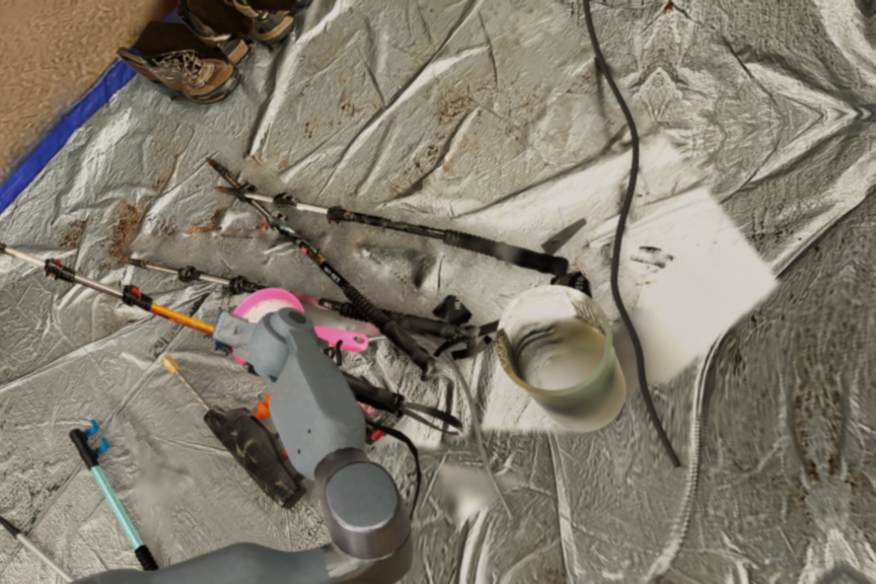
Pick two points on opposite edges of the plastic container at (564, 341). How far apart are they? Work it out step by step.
Real size ≈ 16.4 cm
Opposite edges: (529, 393), (606, 316)
Size in pixels = sqrt((606 - 529)^2 + (393 - 316)^2) = 109 px
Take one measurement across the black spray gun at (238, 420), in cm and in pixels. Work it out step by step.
Real size ≈ 7.7 cm
Opposite edges: (218, 438), (250, 410)
Size in pixels = sqrt((250 - 218)^2 + (438 - 410)^2) = 43 px
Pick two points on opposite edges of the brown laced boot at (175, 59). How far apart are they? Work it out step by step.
Real size ≈ 22.1 cm
Opposite edges: (141, 33), (227, 98)
Size in pixels = sqrt((227 - 141)^2 + (98 - 33)^2) = 108 px
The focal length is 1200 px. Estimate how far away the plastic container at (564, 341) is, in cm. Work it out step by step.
Distance = focal length * real size / size in pixels = 1200 * 16.4 / 109 = 180.6 cm
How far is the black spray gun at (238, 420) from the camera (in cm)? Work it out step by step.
Distance = focal length * real size / size in pixels = 1200 * 7.7 / 43 = 214.9 cm
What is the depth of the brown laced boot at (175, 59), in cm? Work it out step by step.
Distance = focal length * real size / size in pixels = 1200 * 22.1 / 108 = 245.6 cm
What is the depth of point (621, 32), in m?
2.221
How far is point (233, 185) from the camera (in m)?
2.366
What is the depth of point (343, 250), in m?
2.252
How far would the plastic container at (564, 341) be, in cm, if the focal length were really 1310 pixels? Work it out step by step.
Distance = focal length * real size / size in pixels = 1310 * 16.4 / 109 = 197.1 cm
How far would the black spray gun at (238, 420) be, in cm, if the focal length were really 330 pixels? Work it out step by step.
Distance = focal length * real size / size in pixels = 330 * 7.7 / 43 = 59.1 cm
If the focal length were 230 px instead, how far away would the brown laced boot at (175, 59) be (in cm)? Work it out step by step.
Distance = focal length * real size / size in pixels = 230 * 22.1 / 108 = 47.1 cm
